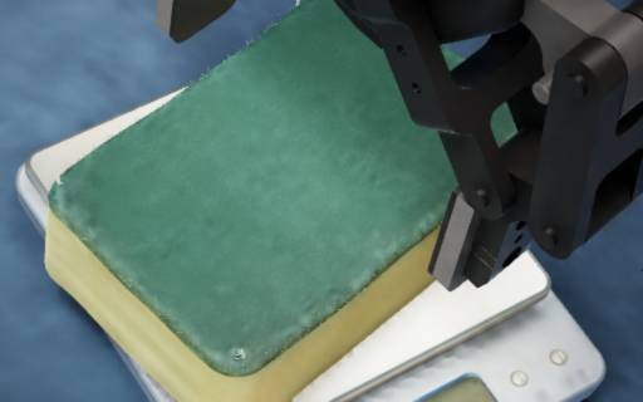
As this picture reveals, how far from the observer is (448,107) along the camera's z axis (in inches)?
17.61

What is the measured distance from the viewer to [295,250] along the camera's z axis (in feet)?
1.676

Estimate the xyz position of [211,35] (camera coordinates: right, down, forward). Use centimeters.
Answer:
(-3.0, -4.5, 59.9)

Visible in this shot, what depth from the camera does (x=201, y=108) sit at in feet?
1.737

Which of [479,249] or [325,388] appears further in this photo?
[325,388]

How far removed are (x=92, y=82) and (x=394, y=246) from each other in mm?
113

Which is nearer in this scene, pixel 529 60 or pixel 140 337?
pixel 529 60

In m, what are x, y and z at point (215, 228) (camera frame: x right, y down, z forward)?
(-0.025, 0.006, 0.511)

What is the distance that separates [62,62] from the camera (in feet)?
1.928

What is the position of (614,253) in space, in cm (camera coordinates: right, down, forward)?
(7.7, 1.4, 57.7)

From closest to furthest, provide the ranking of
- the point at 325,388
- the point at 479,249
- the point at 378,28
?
1. the point at 378,28
2. the point at 479,249
3. the point at 325,388

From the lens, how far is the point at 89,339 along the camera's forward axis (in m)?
0.543

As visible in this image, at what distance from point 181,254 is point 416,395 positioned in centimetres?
7.2

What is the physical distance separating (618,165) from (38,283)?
0.564 feet

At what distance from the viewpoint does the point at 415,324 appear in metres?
0.537

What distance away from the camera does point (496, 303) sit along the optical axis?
543 mm

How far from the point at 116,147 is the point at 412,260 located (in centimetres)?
7.5

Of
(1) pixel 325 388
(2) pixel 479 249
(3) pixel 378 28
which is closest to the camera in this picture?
(3) pixel 378 28

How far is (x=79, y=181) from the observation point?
1.684 feet

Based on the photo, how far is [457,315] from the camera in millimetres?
540

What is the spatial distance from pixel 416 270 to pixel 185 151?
0.063m

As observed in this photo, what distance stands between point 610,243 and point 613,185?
0.125m
